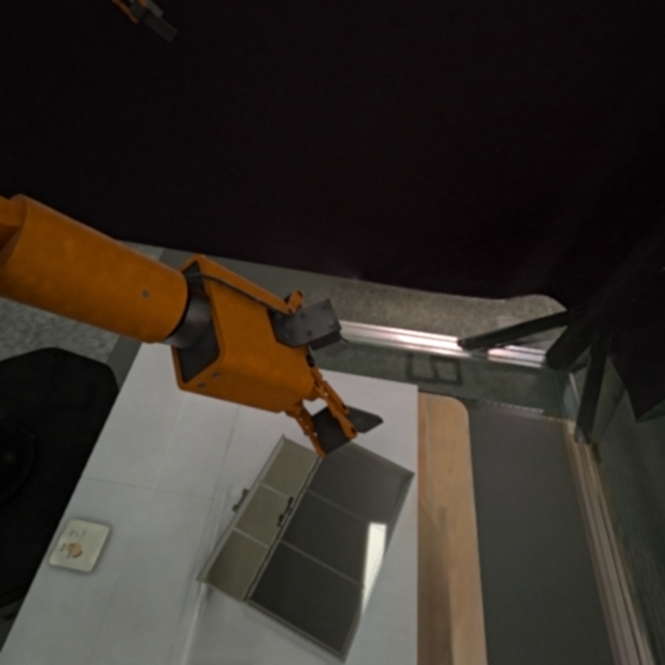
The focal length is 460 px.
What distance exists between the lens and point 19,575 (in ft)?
2.446

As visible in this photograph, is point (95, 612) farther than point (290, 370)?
Yes

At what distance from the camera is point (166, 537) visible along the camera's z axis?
0.625m

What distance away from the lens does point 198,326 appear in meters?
0.254

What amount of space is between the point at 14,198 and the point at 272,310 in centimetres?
15.4

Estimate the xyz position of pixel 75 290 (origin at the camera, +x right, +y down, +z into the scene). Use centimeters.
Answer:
(-11.2, -1.8, 19.9)

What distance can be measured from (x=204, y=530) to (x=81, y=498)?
0.589 feet

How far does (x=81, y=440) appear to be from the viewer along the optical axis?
2.919 ft

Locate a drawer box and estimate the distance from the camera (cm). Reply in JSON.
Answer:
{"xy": [324, 549], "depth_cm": 54.4}

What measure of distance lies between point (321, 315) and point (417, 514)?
48.1 centimetres

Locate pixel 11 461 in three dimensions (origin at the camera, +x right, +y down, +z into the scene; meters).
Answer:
(-0.564, 0.228, 0.805)

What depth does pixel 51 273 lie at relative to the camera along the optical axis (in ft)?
0.622

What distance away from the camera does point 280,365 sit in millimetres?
281

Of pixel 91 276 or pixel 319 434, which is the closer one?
pixel 91 276

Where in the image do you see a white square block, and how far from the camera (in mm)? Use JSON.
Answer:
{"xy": [77, 541], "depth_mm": 604}

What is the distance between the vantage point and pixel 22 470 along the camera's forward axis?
83.3cm

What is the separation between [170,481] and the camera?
0.670 metres

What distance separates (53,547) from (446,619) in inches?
20.95
